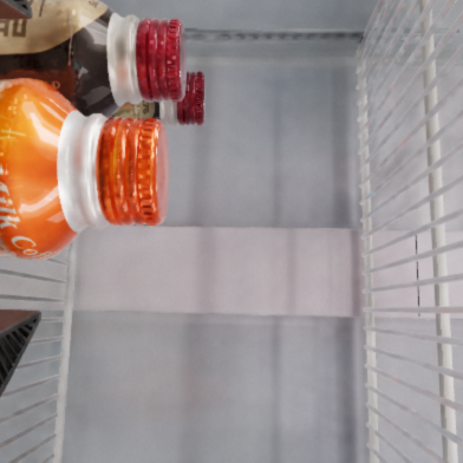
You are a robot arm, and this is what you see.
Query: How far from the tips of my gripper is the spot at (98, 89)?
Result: about 5.2 centimetres
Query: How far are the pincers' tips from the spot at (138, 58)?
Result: about 7.0 centimetres
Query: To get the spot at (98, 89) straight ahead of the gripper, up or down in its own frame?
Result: up
